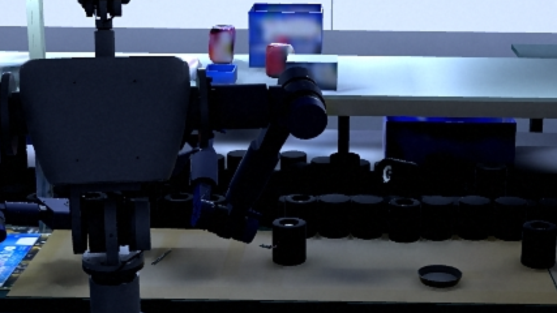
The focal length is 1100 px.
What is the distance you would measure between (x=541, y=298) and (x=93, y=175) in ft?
3.75

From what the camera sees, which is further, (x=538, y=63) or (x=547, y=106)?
(x=538, y=63)

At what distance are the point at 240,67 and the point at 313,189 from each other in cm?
45.0

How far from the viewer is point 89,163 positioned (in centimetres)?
215.4

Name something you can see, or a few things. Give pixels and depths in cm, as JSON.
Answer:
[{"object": "black cylinder", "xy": [431, 228], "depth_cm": 300.2}]

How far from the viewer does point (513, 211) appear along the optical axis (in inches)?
117.19

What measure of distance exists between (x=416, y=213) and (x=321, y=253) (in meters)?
0.29

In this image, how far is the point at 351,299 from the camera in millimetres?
2637

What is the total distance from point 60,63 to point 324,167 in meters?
1.46

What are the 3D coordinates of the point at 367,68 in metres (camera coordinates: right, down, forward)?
(0.269, -0.268, 3.339)

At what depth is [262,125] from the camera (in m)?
2.26

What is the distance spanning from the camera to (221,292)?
8.800ft

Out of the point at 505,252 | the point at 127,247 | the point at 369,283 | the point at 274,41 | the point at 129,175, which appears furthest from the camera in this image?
the point at 274,41

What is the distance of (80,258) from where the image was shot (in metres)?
2.91

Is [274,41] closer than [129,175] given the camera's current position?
No

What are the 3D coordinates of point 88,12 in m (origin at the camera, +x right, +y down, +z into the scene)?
(-0.382, -0.289, 2.234)

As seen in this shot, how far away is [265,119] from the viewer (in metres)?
2.25

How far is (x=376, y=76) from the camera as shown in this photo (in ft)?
10.59
